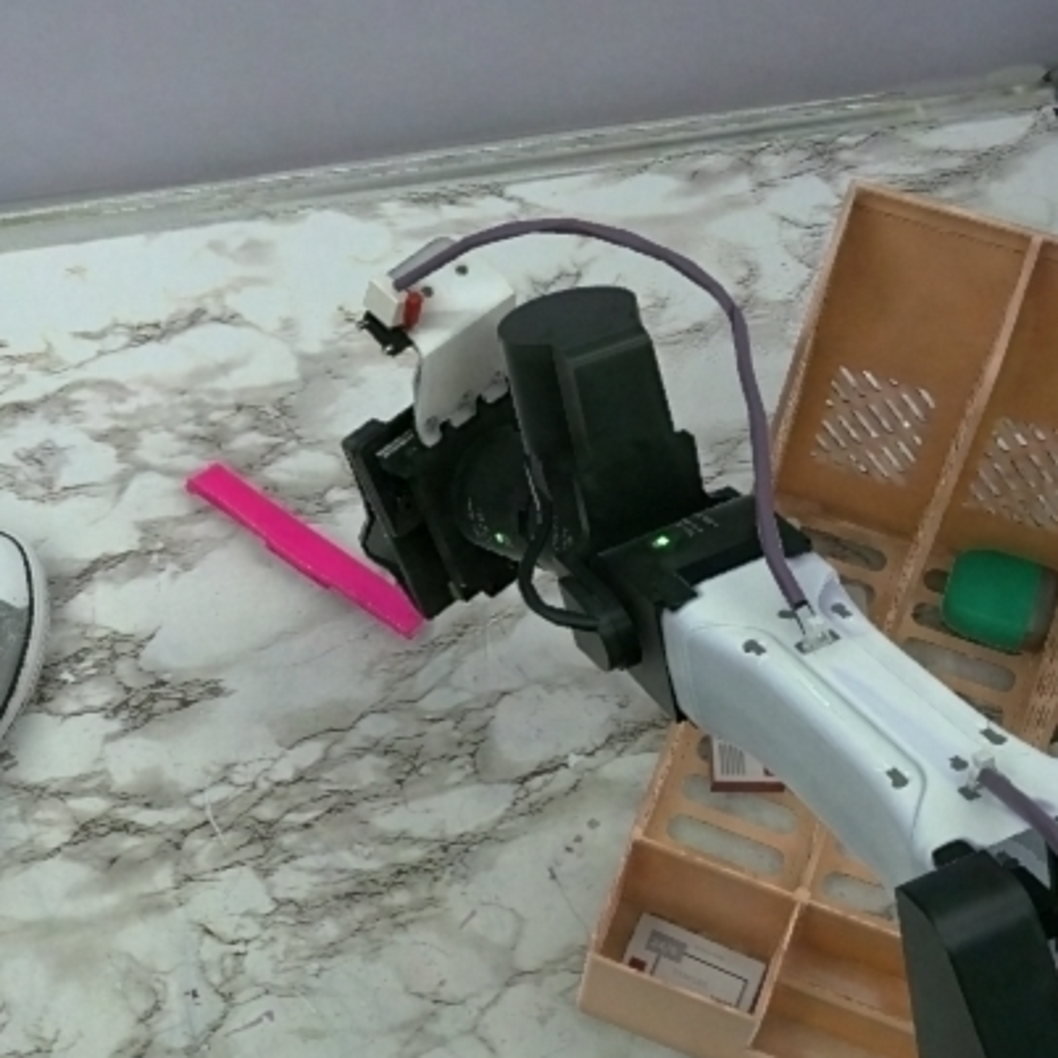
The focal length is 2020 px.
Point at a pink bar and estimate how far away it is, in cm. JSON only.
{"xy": [264, 525], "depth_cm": 114.4}
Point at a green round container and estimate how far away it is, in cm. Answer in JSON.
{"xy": [993, 593], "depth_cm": 107.5}
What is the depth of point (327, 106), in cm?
126.0
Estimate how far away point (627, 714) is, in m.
1.088
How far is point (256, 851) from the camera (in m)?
1.066
